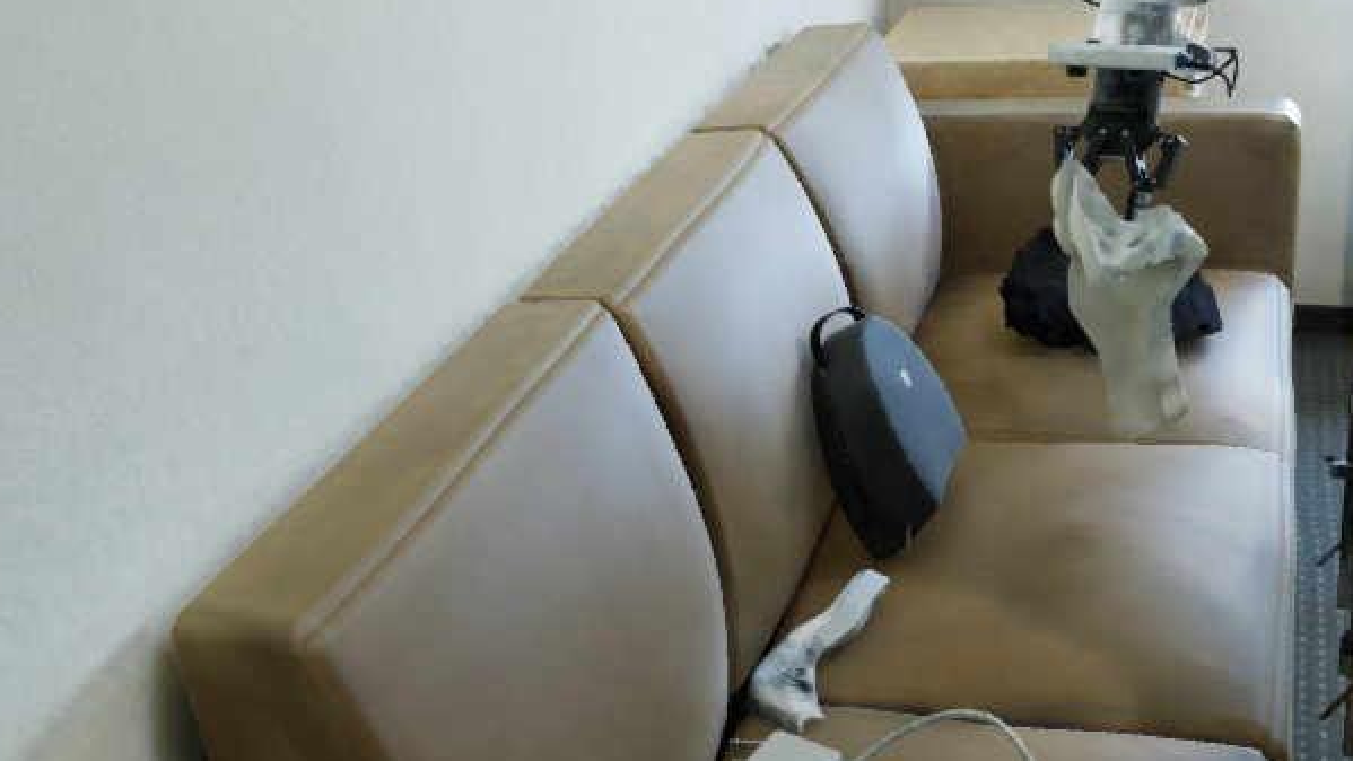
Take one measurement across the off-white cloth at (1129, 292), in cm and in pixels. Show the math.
True size ≈ 13.9 cm
Edges: (1068, 304), (1185, 282)
Size in pixels = √((1185 − 1068)² + (304 − 282)²) = 119 px
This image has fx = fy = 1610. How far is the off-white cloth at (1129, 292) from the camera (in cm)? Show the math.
Distance = focal length × true size / size in pixels = 1610 × 13.9 / 119 = 188.1 cm
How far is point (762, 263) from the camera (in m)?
1.896
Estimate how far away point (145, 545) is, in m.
1.160
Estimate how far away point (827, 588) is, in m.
1.878
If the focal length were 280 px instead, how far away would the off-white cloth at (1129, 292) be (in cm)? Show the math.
Distance = focal length × true size / size in pixels = 280 × 13.9 / 119 = 32.7 cm
